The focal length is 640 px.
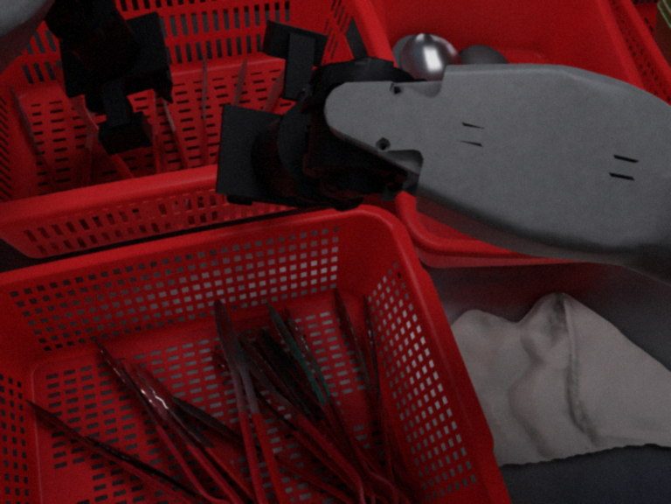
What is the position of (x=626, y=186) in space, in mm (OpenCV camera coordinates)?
(142, -32, 312)

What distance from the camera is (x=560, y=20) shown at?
871mm

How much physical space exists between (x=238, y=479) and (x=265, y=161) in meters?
0.30

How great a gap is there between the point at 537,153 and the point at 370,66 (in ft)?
0.33

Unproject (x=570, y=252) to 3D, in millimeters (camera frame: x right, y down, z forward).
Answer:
(121, 0, 329)

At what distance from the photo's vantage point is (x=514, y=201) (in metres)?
0.32

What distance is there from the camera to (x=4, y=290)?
56.0 cm

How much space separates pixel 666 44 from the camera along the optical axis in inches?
34.73

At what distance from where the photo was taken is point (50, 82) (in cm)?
79.2

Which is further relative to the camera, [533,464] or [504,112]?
[533,464]

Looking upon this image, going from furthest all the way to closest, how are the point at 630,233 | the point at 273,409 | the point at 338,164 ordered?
the point at 273,409 → the point at 338,164 → the point at 630,233

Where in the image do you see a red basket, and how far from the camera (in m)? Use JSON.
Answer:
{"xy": [366, 249], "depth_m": 0.655}

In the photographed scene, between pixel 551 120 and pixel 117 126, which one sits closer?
pixel 551 120

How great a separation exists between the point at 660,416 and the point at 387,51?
0.48m

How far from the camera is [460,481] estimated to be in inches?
21.66

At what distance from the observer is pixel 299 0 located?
799 millimetres

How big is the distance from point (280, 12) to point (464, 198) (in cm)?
57.6

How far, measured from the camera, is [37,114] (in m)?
0.79
